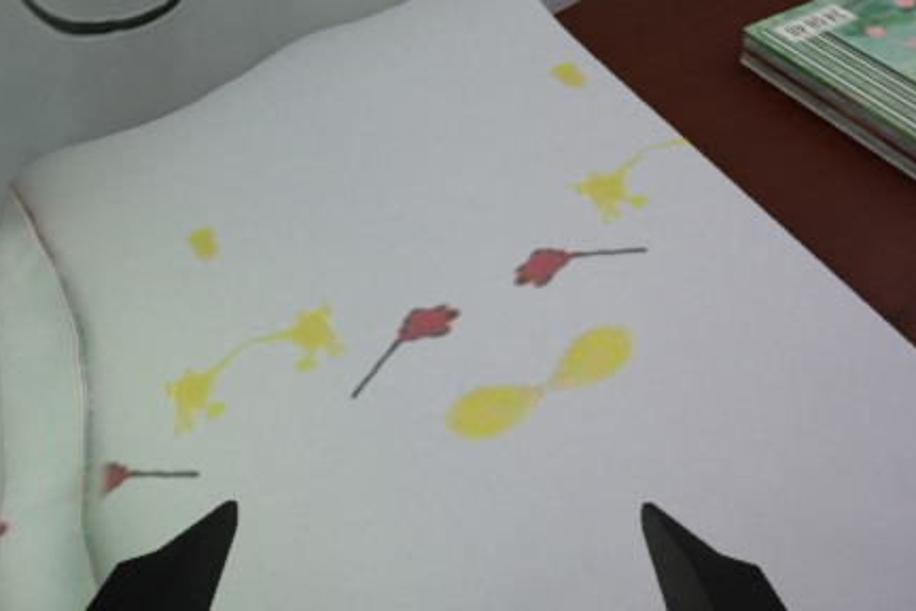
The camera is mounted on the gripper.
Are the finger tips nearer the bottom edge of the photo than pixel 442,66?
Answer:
yes
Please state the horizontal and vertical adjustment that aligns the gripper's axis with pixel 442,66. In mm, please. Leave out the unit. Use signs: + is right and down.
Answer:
[-1, -101]
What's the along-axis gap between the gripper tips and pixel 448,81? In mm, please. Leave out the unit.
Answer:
351
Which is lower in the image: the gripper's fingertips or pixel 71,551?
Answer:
pixel 71,551
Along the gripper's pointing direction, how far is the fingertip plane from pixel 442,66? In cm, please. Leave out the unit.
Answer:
36.3
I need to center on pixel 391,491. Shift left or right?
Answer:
left
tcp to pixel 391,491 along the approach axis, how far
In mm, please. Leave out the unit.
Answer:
127
